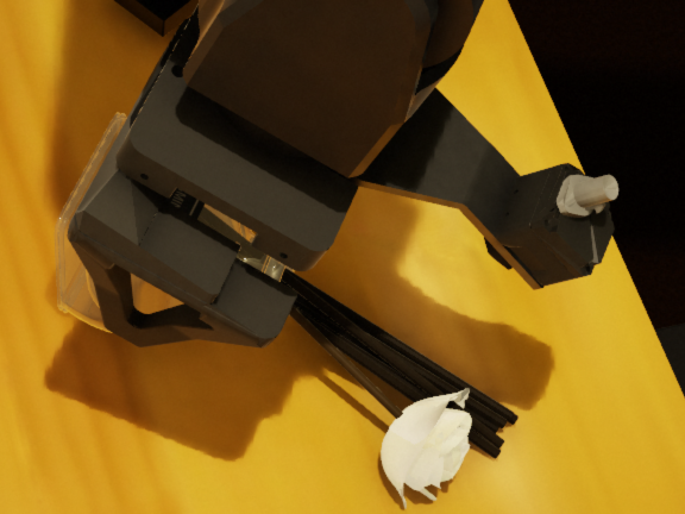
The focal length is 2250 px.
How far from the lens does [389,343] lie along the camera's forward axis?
0.74m

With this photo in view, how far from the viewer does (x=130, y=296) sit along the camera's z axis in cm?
69.1

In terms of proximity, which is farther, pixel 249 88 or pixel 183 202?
pixel 183 202

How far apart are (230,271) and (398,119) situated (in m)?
0.08

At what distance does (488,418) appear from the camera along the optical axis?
2.423 feet

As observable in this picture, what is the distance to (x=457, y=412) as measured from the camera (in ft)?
2.40

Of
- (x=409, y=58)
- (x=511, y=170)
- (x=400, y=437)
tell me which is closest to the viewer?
(x=409, y=58)

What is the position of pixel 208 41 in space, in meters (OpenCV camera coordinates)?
(-0.036, -0.057, 0.597)

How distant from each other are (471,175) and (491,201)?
0.01 metres

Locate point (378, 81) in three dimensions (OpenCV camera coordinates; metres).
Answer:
(0.009, -0.045, 0.584)

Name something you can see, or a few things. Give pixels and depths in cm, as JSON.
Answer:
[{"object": "white artificial rose", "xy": [434, 430], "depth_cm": 71.4}, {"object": "black reed", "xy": [490, 402], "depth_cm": 73.9}]

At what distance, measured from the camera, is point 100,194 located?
2.067 feet

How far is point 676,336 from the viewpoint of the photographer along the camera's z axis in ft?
4.51

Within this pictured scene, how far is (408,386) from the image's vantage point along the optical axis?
73.5cm

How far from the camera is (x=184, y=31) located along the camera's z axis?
646 mm

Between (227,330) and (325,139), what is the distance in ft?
0.23

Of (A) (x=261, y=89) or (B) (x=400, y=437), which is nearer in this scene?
(A) (x=261, y=89)

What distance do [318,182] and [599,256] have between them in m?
0.09
